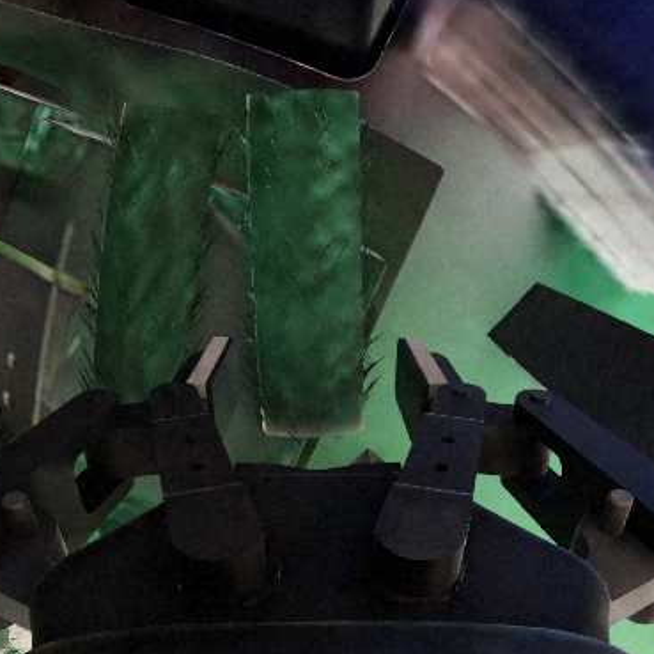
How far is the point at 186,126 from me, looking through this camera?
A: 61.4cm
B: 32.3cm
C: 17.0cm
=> C
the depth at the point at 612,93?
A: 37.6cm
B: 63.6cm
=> A
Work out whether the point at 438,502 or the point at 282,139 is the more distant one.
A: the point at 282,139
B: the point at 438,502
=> A
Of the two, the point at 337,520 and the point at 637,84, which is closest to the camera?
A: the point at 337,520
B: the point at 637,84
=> A
